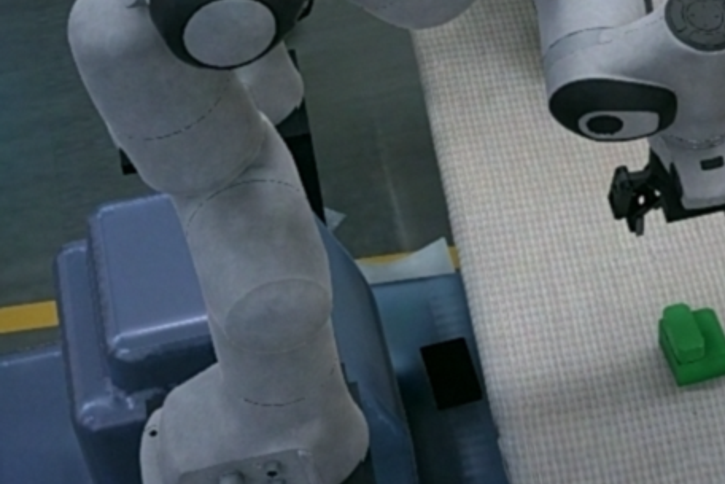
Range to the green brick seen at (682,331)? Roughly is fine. 2.1m
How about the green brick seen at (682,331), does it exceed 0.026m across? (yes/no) Yes
